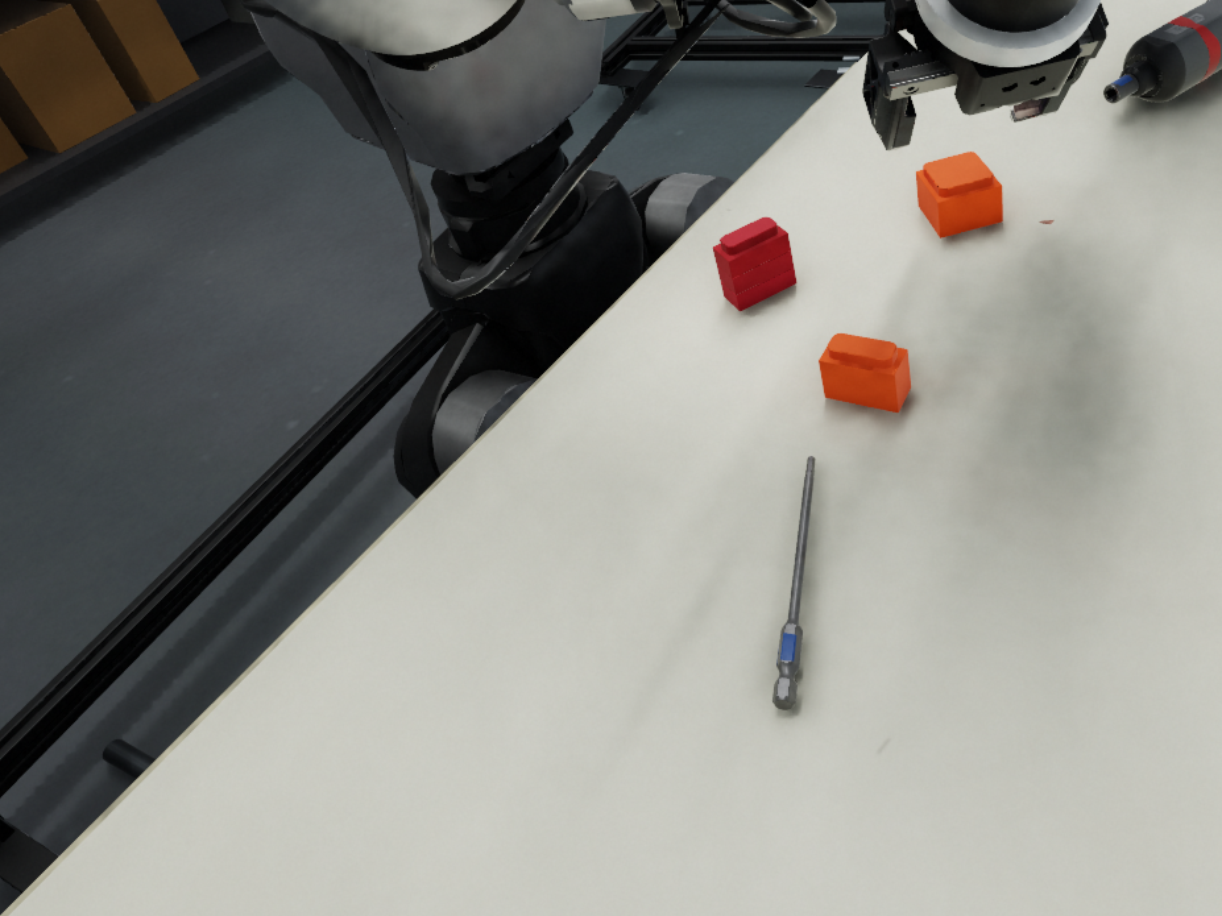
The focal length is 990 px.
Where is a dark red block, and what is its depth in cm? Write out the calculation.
Location: (757, 266)
Edges: (719, 280), (789, 245)
Size in the image = √((789 - 719)² + (280 - 245)²) = 78 px
Actual size ≈ 3.6 cm
Depth = focal length · actual size / size in the image = 990 · 3.6 / 78 = 45.7 cm
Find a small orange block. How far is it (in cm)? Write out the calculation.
Location: (865, 373)
Edges: (818, 361), (910, 380)
Size in the image = √((910 - 818)² + (380 - 361)²) = 94 px
Actual size ≈ 3.7 cm
Depth = focal length · actual size / size in the image = 990 · 3.7 / 94 = 39.0 cm
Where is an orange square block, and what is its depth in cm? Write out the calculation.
Location: (965, 185)
Edges: (949, 157), (969, 230)
Size in the image = √((969 - 949)² + (230 - 157)²) = 76 px
Actual size ≈ 3.7 cm
Depth = focal length · actual size / size in the image = 990 · 3.7 / 76 = 48.2 cm
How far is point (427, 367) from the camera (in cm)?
176.0
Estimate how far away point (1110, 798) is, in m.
0.260
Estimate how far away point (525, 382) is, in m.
0.599
